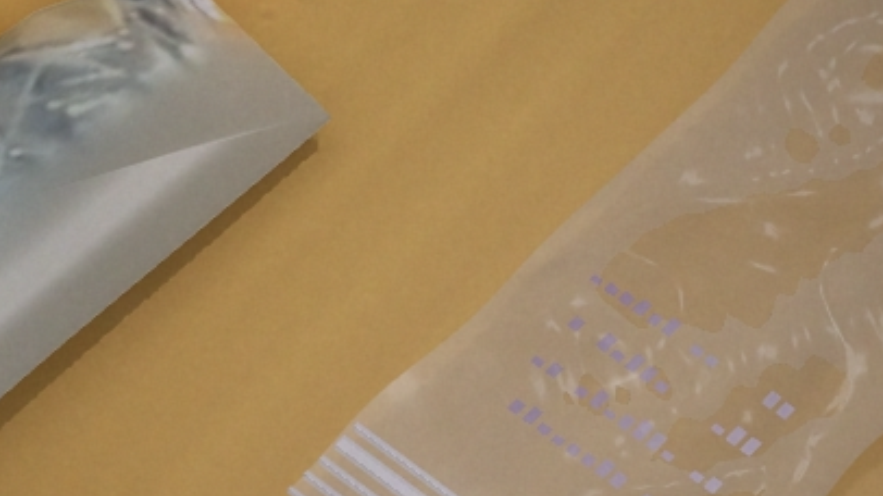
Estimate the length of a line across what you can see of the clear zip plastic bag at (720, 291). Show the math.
Actual size ≈ 6.5 cm
Edges: (609, 182), (874, 442)
Size in pixels = √((874 − 609)² + (442 − 182)²) = 371 px
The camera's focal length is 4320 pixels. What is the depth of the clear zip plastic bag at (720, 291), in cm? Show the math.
Distance from the camera = focal length × actual size / size in pixels = 4320 × 6.5 / 371 = 75.7 cm
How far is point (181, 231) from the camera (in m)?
0.72
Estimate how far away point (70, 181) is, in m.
0.72
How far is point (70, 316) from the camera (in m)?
0.71
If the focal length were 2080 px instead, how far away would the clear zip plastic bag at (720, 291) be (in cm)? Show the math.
Distance from the camera = focal length × actual size / size in pixels = 2080 × 6.5 / 371 = 36.4 cm
